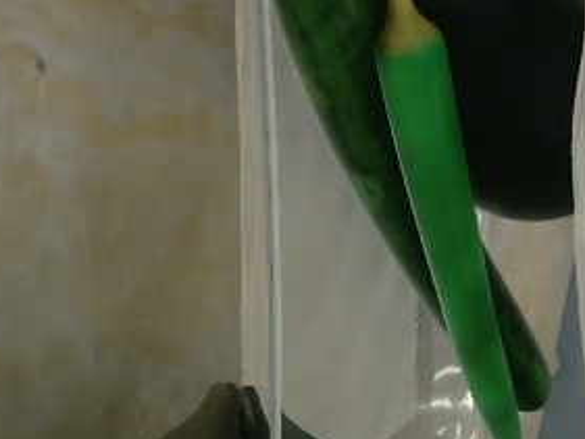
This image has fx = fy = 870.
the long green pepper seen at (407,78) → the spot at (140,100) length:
7.7 centimeters
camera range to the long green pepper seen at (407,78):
22.1 centimeters
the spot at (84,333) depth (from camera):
23.9 centimeters
